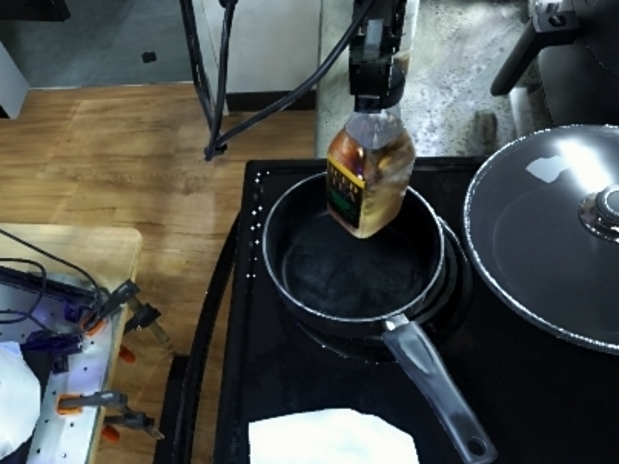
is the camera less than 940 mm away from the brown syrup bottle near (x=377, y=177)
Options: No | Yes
Yes
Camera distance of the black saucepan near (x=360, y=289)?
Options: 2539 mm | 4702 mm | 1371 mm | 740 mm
740 mm
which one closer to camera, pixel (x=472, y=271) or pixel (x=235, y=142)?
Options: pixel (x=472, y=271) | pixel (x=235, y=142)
pixel (x=472, y=271)
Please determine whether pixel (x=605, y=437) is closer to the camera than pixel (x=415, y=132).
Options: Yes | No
Yes
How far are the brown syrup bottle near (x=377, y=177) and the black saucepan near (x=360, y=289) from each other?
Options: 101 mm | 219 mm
219 mm
